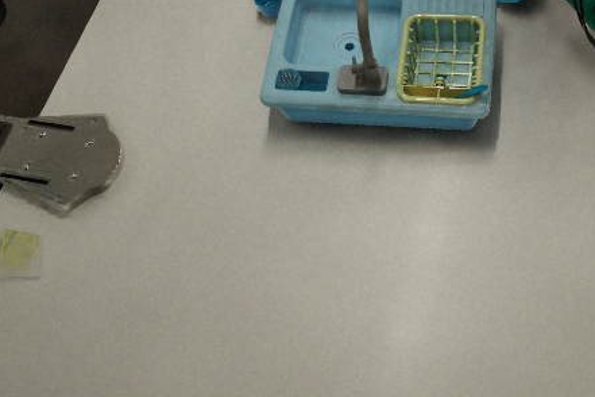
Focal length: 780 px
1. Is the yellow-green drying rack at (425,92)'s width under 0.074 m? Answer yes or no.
No
